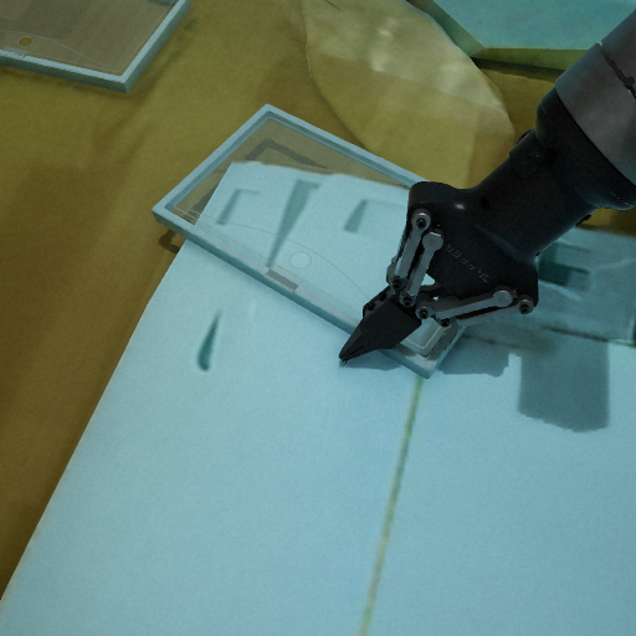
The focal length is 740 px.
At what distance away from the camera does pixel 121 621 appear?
0.387 meters

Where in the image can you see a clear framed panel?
[275,190]

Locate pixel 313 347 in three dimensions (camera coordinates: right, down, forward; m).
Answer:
(-0.003, 0.019, 0.476)

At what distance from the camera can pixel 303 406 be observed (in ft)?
1.484

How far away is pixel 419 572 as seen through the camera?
0.396m

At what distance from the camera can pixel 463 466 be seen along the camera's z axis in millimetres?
428

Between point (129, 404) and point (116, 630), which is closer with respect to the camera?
point (116, 630)

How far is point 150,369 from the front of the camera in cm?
47.0

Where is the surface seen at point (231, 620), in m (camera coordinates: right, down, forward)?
(-0.045, 0.158, 0.386)

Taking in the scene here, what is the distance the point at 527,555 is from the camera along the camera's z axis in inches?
15.72

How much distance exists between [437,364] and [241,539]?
0.159 meters

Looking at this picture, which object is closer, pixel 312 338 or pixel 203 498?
pixel 203 498

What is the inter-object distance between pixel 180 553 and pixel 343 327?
17.0 centimetres

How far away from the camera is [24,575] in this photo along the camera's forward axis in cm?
40.2

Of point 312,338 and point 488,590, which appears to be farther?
point 312,338

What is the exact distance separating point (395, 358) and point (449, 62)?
321 mm

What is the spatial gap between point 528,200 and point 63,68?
481 millimetres

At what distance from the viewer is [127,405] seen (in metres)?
0.457
